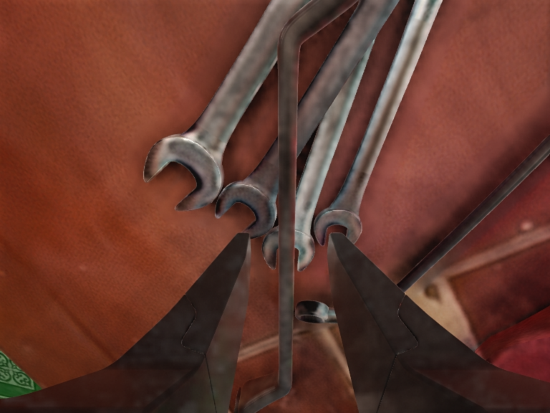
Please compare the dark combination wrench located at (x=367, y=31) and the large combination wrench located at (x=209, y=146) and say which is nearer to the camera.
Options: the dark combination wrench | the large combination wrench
the dark combination wrench
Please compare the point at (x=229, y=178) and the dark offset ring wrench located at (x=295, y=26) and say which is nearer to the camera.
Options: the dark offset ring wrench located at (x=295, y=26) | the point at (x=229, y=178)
the dark offset ring wrench located at (x=295, y=26)
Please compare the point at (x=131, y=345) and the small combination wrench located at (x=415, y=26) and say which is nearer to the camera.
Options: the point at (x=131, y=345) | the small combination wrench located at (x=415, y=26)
the small combination wrench located at (x=415, y=26)
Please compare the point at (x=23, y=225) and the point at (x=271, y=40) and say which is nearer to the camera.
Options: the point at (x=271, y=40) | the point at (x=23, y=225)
the point at (x=271, y=40)
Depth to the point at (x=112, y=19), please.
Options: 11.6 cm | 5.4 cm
11.6 cm
